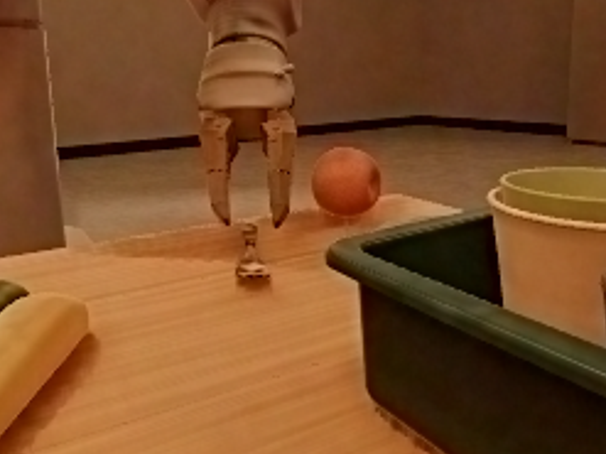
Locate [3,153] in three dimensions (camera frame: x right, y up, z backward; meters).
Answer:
(-0.373, 0.094, -0.663)

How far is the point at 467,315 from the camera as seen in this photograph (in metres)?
0.184

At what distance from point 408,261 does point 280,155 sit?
236mm

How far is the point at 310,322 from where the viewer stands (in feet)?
1.181

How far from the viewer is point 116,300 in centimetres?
39.6

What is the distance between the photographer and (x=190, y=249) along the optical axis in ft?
1.668

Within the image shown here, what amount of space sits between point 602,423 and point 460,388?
53 millimetres

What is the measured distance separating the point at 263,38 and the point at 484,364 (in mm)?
411

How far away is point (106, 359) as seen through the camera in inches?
12.45

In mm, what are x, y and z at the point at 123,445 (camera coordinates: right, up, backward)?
(-78, -92, -246)

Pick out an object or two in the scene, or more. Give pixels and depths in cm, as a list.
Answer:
- green cup (558,200): 23.4 cm
- round fruit (339,195): 56.7 cm

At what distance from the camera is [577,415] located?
17.4 centimetres

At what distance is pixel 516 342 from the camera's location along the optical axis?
0.556ft

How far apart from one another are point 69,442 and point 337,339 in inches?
6.03

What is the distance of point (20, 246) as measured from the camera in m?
0.703
